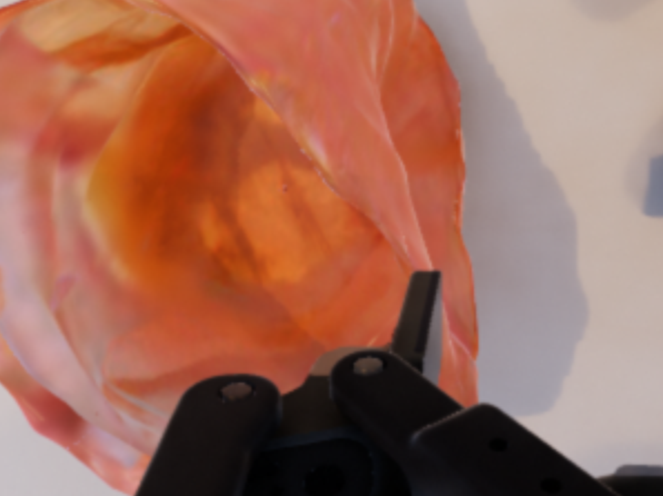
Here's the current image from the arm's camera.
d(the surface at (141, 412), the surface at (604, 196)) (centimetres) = 26
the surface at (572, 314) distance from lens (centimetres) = 40
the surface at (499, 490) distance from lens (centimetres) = 8
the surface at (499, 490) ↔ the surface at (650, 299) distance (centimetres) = 35
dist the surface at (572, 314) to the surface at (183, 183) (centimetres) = 22
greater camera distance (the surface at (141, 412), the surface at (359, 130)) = surface at (141, 412)
